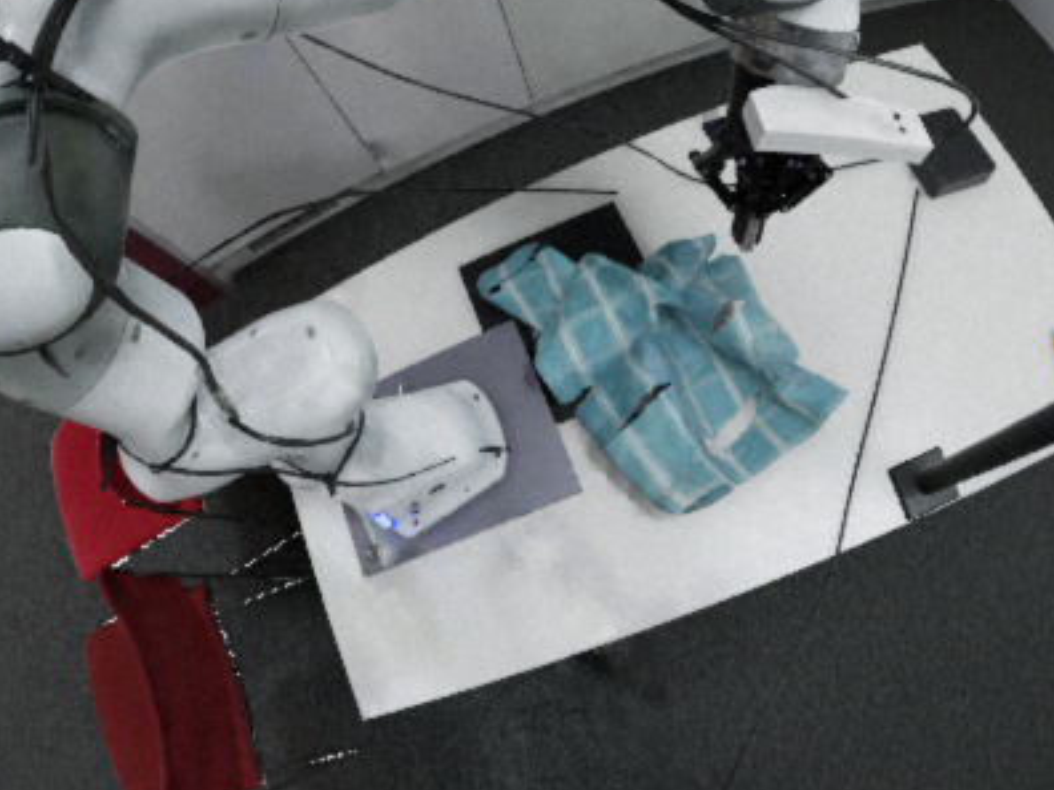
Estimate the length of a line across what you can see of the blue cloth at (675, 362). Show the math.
Real span ≈ 32.7 cm
Edge pixels: (588, 254), (762, 470)
Span in the image = sqrt((762 - 588)^2 + (470 - 254)^2) = 277 px
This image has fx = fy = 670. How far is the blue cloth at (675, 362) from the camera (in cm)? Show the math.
Depth = focal length * real span / span in the image = 670 * 32.7 / 277 = 79.1 cm
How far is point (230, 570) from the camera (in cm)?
175.6
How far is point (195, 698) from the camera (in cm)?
107.0
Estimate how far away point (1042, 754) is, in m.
1.225
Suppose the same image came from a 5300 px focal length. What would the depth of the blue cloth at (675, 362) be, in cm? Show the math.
Depth = focal length * real span / span in the image = 5300 * 32.7 / 277 = 625.7 cm
